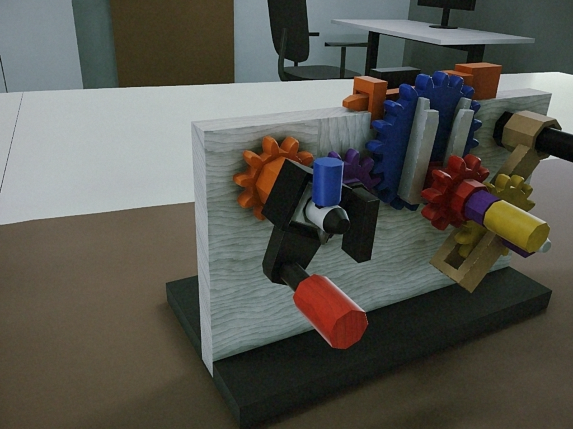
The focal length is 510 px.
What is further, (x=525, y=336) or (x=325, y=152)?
(x=525, y=336)

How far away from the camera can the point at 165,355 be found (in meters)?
0.413

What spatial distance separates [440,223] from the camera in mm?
366

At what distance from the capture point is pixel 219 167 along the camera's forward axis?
319 millimetres

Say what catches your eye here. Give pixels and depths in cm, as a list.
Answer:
- crank [339, 319]: 24.4 cm
- blue gear wheel [403, 142]: 36.6 cm
- red gear [442, 209]: 35.6 cm
- blue octagonal cylinder [325, 189]: 27.0 cm

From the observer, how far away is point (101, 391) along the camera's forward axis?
1.233ft

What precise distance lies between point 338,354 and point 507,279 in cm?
21.1

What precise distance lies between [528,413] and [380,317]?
0.129 m

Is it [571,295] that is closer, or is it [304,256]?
[304,256]

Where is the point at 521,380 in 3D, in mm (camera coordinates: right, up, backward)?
(184, -130, -401)

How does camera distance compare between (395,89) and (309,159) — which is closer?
(309,159)

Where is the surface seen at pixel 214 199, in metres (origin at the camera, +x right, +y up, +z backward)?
(-0.046, 0.009, -0.326)

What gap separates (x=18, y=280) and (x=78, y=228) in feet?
0.375

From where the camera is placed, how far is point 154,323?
1.477 ft

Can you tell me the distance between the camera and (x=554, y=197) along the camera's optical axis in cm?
75.0

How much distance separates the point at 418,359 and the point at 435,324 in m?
0.033

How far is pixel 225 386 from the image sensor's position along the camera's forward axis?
0.359 m

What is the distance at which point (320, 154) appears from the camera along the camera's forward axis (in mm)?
352
